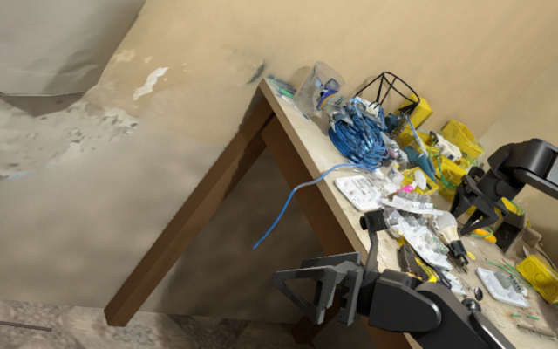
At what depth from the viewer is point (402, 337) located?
121.1cm

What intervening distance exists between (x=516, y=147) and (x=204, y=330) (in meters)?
1.041

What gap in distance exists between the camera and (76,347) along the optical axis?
1755mm

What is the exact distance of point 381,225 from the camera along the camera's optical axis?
89.0 centimetres

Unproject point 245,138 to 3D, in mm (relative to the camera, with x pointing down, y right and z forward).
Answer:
(-78, -73, 1616)

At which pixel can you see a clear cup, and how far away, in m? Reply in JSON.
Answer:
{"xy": [318, 84], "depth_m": 1.507}

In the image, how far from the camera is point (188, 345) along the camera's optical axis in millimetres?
1996

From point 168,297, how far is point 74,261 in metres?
0.337

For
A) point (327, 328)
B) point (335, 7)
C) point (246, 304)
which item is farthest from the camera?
point (327, 328)

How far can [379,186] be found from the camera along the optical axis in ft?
4.791

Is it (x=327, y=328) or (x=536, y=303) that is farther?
(x=327, y=328)

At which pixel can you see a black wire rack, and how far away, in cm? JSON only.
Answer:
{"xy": [409, 113], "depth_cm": 164.7}

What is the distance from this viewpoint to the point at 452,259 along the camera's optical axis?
143.2 cm

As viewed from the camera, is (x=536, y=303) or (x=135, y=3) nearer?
(x=135, y=3)

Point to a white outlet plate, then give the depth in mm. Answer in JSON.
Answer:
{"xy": [495, 285], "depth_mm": 1451}

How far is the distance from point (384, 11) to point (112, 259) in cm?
85.0

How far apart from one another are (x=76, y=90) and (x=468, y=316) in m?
0.859

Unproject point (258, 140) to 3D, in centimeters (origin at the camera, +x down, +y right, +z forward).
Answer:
(-7.4, -4.4, 161.1)

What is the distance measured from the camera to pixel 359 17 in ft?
5.108

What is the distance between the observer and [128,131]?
4.997ft
